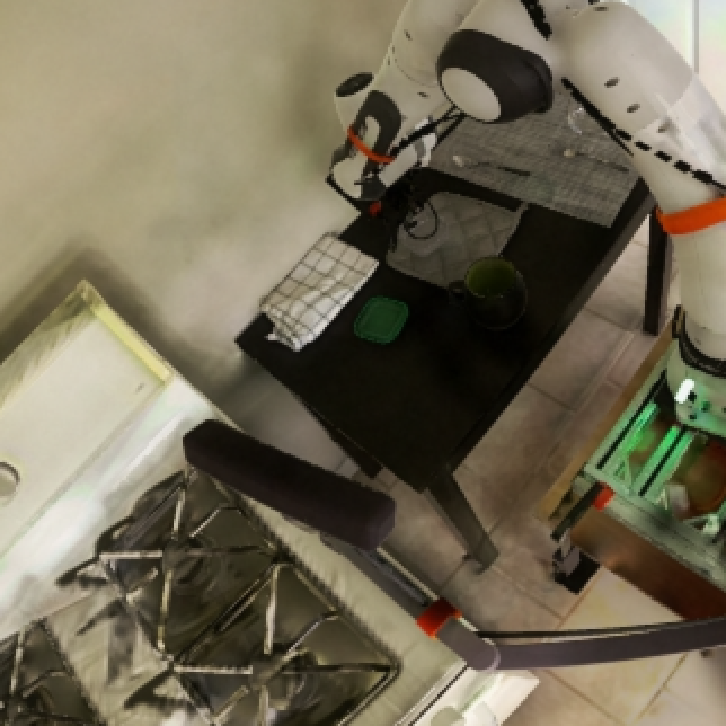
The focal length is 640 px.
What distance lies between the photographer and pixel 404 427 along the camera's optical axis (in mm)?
1059

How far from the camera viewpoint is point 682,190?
1.789 feet

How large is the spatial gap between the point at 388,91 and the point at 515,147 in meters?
0.645

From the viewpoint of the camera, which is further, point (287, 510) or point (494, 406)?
point (494, 406)

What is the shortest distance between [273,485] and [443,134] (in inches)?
45.61

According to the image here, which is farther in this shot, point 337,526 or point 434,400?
point 434,400

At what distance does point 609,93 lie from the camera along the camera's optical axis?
50.7 centimetres

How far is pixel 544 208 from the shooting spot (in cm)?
118.8

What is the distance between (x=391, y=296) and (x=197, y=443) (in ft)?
2.574

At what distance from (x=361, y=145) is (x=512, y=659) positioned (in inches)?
25.68

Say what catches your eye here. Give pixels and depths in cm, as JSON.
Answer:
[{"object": "white checked cloth", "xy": [321, 289], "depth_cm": 123.6}, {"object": "mug", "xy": [508, 298], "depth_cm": 100.1}]

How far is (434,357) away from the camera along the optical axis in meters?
1.107

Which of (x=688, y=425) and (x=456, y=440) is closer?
(x=688, y=425)

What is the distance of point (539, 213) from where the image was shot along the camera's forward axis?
3.891 ft

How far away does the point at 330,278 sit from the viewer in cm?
124.9

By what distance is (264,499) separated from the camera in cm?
43.9

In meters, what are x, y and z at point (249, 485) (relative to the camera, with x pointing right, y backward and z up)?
(-0.079, -0.442, -0.087)

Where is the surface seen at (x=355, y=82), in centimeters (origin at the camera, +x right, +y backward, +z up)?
(-1.4, -94.1, 44.0)
